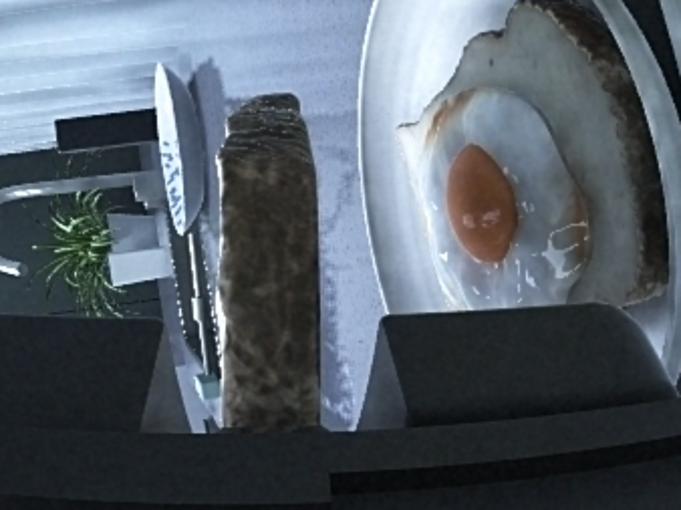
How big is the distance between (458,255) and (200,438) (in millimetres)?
220

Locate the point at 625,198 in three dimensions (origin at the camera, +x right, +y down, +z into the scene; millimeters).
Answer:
(71, -12, 180)

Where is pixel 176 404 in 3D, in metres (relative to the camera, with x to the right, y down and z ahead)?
(-0.013, 0.012, 0.057)

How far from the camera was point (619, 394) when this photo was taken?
0.156 ft

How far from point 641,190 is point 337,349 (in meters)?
0.361

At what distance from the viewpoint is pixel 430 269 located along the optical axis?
0.324m

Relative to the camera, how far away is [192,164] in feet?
3.141

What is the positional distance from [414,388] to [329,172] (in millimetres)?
430

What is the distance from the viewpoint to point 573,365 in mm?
49

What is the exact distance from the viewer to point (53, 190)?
134.6 cm

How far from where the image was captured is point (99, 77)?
1234mm

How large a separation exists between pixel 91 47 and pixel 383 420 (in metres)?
1.089

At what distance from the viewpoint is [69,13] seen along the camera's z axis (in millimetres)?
882

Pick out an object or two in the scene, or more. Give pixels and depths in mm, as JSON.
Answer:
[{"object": "bread slice", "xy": [258, 381], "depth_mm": 130}, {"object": "potted plant", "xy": [117, 232], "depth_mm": 1958}, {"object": "fried egg", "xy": [484, 140], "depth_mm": 221}]

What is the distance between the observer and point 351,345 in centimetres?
48.9
